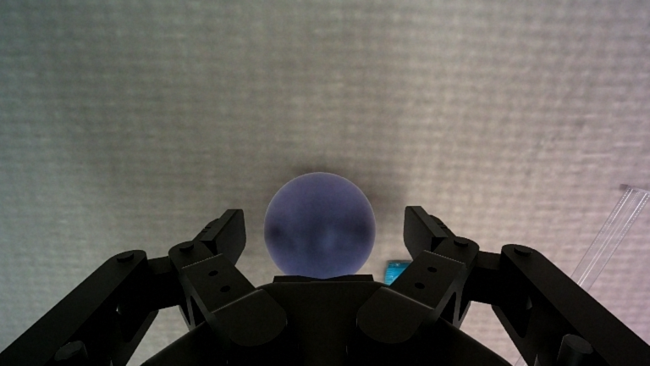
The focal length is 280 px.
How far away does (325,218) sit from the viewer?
0.130 metres

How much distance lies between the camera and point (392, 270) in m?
0.200

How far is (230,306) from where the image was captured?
6.1 cm

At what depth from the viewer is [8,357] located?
58 mm

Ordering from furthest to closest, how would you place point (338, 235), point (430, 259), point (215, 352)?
point (338, 235) > point (430, 259) > point (215, 352)

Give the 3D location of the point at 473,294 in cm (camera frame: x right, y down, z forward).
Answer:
(5.3, 4.0, 9.9)

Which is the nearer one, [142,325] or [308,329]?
[308,329]

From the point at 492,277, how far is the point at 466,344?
43 mm

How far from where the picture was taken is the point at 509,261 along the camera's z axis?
0.091m

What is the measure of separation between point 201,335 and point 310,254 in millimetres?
69

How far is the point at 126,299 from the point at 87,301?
0.020 metres

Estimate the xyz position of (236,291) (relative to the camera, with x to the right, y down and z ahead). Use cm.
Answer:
(-2.2, 2.7, 7.0)

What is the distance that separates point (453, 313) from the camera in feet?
0.267

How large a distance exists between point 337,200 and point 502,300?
75 mm

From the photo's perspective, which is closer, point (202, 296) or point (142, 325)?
point (202, 296)

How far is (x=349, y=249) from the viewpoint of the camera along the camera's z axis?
5.20 inches

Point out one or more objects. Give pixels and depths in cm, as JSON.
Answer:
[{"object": "purple ball", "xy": [300, 229], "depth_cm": 12.9}]

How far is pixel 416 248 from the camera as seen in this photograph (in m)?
0.127
